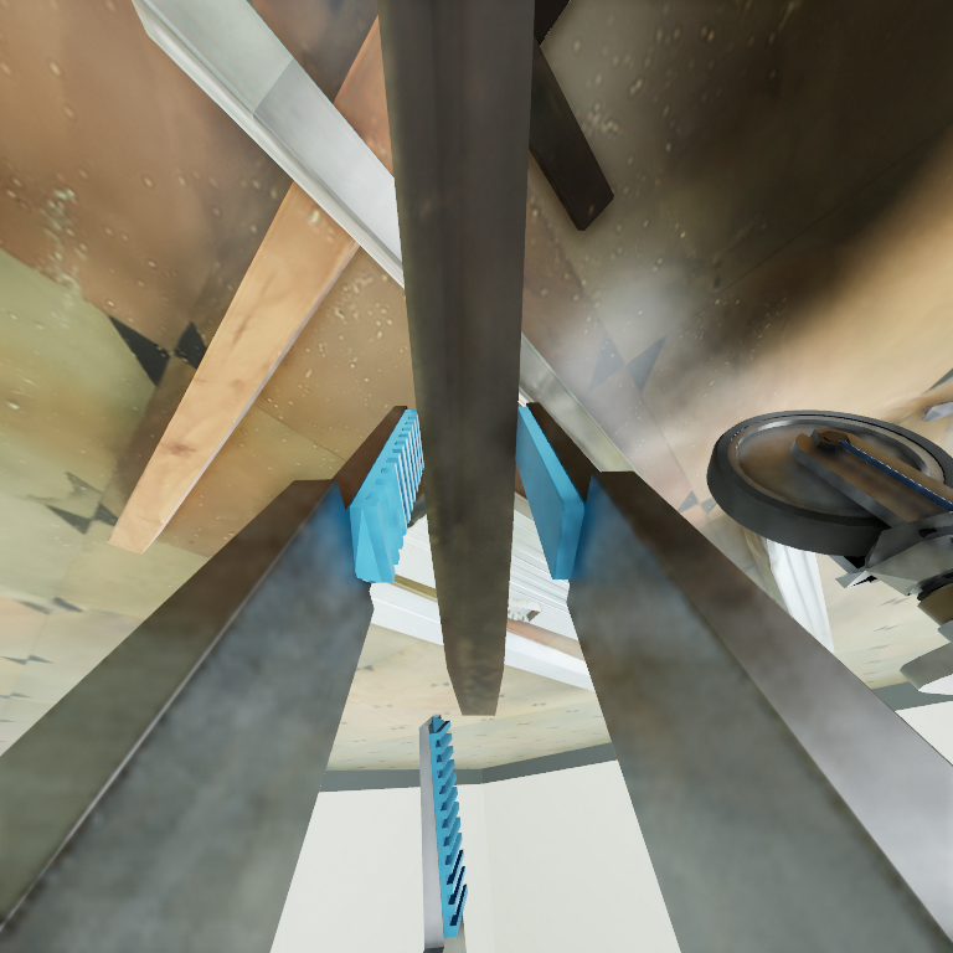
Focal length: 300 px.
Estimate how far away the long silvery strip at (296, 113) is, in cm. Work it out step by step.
Physical size ≈ 4.3 cm
Opposite edges: (263, 148), (320, 90)
Apparent size = √((320 - 263)² + (148 - 90)²) = 81 px
Depth = focal length · physical size / apparent size = 300 · 4.3 / 81 = 15.9 cm
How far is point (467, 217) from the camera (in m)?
0.06
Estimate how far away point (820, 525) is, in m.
0.25
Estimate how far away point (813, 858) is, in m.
0.01
